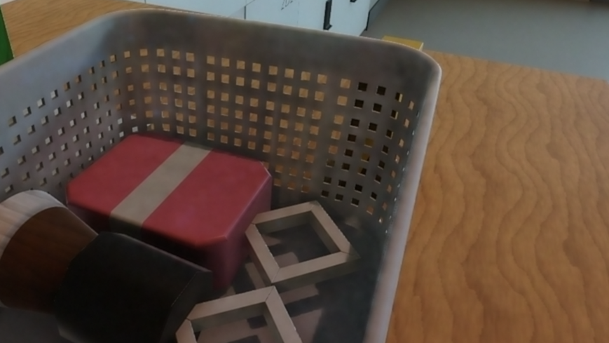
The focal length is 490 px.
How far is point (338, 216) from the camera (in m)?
0.160
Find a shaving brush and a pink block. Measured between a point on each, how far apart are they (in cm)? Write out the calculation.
Shaving brush: at (113, 276), depth ≈ 10.3 cm
Pink block: at (143, 195), depth ≈ 13.5 cm
Gap in the image plane ≈ 1.5 cm
Depth gap = 13.5 - 10.3 = 3.2 cm
Straight-line distance = sqrt(gap in the image plane^2 + depth gap^2) = sqrt(1.5^2 + 3.2^2) = 3.5 cm
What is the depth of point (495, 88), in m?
0.249
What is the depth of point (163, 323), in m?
0.098
